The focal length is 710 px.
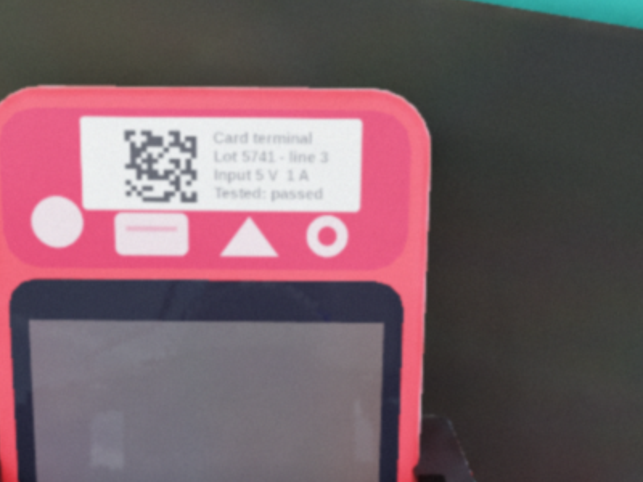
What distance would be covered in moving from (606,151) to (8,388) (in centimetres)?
12.7

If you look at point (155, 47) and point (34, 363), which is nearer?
point (34, 363)

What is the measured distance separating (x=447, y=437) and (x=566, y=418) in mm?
67

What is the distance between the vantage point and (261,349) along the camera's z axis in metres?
0.10

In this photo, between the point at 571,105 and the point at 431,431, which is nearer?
the point at 431,431

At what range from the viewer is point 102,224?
96 millimetres

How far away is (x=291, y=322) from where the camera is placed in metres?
0.10

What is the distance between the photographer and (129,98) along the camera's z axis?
0.307ft

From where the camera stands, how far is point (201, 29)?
0.15 m

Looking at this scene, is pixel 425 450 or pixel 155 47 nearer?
pixel 425 450

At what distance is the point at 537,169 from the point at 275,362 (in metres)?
0.08

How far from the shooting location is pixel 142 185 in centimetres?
9.5

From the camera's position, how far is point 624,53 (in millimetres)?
151

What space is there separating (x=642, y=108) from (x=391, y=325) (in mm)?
89

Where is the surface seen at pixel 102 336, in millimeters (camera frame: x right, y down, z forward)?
(-31, 14, 98)

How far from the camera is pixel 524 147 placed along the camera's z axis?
0.15 m

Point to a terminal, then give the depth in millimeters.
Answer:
[180, 302], 98 millimeters

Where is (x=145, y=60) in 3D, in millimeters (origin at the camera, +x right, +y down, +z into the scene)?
(-38, -39, 149)
